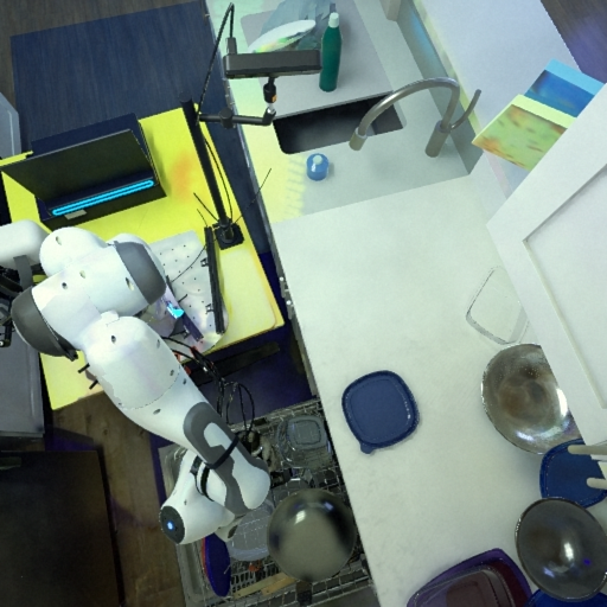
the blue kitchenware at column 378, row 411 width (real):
18.7 cm
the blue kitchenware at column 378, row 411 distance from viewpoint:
107.9 cm
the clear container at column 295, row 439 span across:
16.1 cm
